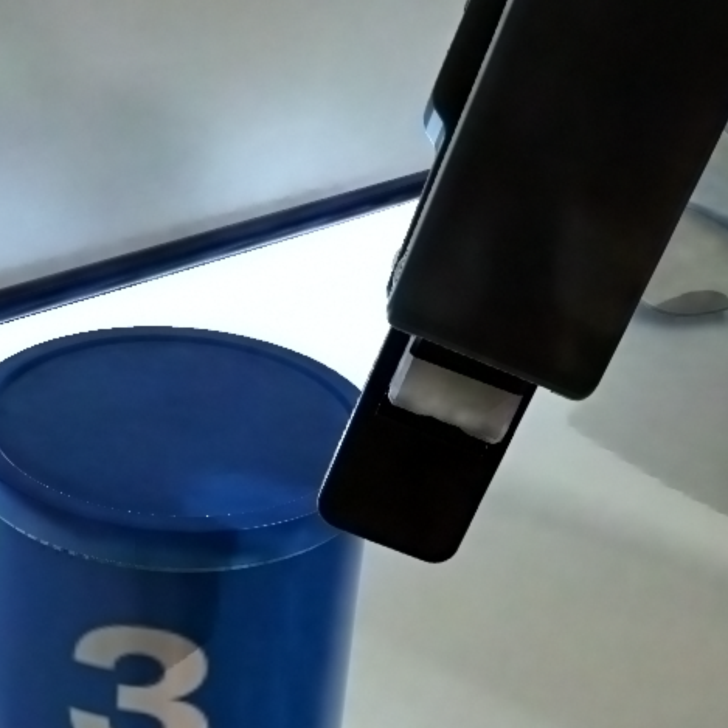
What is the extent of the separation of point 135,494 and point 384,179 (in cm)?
62.7

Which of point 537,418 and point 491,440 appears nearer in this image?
point 491,440

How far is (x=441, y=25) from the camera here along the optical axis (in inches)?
33.90

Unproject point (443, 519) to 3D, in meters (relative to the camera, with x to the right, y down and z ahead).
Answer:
(0.012, 0.023, 0.228)

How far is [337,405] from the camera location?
301 mm

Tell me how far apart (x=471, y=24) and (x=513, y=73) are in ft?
0.135

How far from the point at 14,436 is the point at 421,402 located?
0.099 metres

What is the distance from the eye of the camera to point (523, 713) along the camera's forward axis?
0.547 m

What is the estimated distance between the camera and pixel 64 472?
267 millimetres

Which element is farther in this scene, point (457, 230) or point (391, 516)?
point (391, 516)

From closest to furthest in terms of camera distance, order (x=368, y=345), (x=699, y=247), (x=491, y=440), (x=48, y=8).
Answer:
(x=491, y=440) → (x=48, y=8) → (x=368, y=345) → (x=699, y=247)

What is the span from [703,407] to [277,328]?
0.219m

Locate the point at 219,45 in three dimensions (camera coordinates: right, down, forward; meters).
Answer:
(-0.069, -0.151, 0.740)

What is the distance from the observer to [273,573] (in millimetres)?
266

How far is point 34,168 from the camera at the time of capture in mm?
684

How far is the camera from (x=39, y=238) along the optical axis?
27.63 inches

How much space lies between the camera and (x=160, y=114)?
728 mm

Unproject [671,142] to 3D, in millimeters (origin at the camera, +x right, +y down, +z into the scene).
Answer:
(34, -25, 175)

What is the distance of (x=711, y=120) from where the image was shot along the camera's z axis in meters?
0.174

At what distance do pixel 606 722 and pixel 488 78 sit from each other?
1.347 ft

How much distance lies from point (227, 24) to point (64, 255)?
135mm

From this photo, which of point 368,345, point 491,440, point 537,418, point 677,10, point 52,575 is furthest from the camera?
point 368,345

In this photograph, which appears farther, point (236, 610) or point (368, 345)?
point (368, 345)
